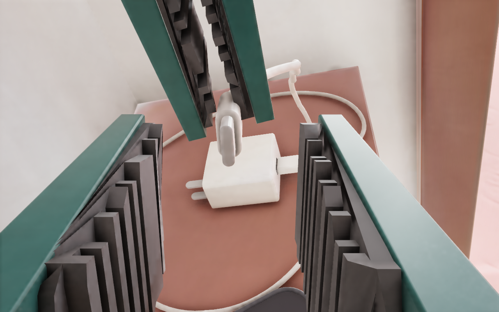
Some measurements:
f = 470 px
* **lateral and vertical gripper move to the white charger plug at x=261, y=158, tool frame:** Right by 15mm; down by 93mm
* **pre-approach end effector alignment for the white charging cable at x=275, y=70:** Right by 14mm; up by 1mm
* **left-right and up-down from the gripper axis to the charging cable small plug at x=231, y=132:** Left by 0mm; up by 7mm
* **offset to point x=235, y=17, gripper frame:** Right by 1mm; up by 27mm; forward by 16mm
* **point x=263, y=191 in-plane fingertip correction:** Right by 16mm; down by 113mm
